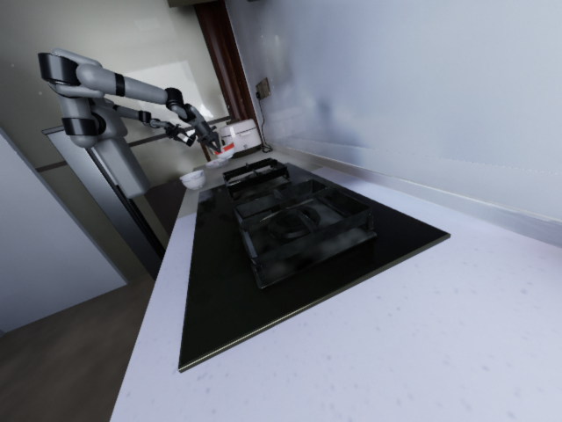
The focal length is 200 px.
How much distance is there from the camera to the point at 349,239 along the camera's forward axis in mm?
365

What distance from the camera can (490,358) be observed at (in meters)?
0.188

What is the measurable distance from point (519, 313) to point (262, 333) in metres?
0.288

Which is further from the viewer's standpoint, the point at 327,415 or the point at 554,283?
the point at 554,283

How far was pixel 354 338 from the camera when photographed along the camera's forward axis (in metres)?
0.230

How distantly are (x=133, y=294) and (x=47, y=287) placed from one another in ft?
2.163

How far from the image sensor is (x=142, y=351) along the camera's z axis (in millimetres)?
282

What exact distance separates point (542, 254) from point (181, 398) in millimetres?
480

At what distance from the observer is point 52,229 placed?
4.919 ft

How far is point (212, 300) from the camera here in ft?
1.052

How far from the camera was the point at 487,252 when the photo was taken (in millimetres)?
285

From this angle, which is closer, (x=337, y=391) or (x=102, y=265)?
(x=337, y=391)

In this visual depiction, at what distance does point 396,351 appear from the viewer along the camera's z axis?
210mm

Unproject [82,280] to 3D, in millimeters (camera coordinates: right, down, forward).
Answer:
(-1688, 595, 1701)

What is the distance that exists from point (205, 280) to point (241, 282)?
0.248 feet

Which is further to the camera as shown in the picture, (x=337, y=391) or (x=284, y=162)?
(x=284, y=162)

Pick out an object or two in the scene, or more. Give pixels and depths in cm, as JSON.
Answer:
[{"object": "black kitchen equipment", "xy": [359, 214], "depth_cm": 32.6}, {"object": "white rice cooker", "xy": [242, 137], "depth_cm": 138.2}]

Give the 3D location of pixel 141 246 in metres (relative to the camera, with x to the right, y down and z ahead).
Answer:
(-0.789, 0.202, 1.132)
